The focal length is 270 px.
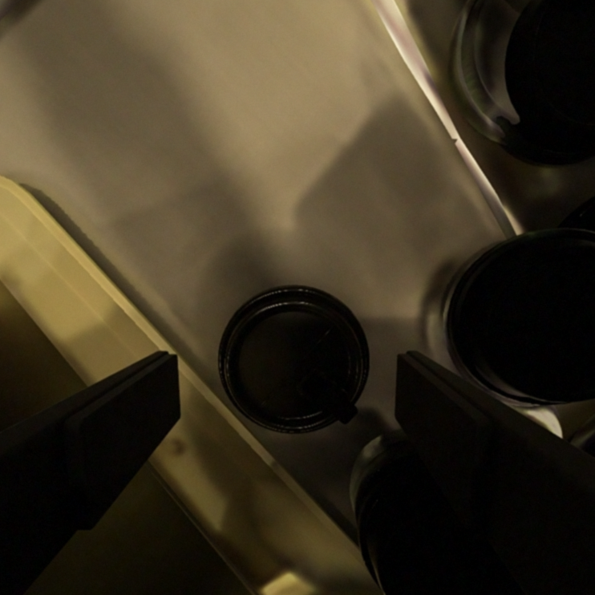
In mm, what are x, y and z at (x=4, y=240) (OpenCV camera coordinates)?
(-153, -29, 145)

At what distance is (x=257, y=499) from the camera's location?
0.528 feet

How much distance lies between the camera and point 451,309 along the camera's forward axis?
0.14 m

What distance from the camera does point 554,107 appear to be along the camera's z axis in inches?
5.10

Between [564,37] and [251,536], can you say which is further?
[251,536]

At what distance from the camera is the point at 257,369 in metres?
0.16

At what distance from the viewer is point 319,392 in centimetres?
15.4

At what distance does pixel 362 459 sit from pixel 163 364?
14.1 cm

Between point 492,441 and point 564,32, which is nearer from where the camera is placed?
point 492,441

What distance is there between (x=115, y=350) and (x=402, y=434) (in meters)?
0.17

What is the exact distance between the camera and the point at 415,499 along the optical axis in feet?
0.41

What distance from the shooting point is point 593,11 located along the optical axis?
123 millimetres

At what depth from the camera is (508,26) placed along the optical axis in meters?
0.13

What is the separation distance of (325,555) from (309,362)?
121 mm

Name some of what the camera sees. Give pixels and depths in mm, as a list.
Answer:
- black flip tab lid (275,375): 156 mm
- clear lid (472,89): 141 mm

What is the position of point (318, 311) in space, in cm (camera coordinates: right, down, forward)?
(1.2, 0.8, 14.9)

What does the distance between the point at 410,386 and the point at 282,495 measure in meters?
0.13

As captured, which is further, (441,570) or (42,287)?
(42,287)
